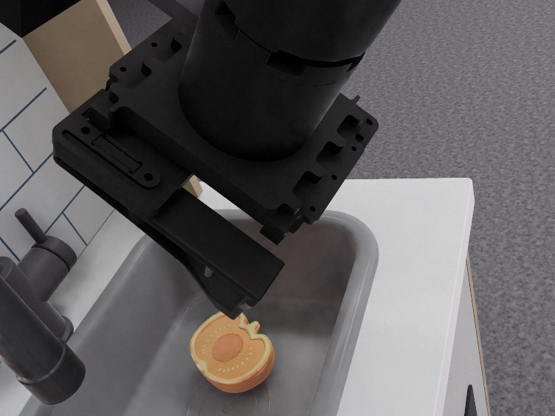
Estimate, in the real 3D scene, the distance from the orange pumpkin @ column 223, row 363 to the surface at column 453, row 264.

15.4cm

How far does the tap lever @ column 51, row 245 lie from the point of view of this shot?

36.8cm

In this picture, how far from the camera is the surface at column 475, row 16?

186.4cm

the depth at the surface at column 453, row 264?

32.3cm

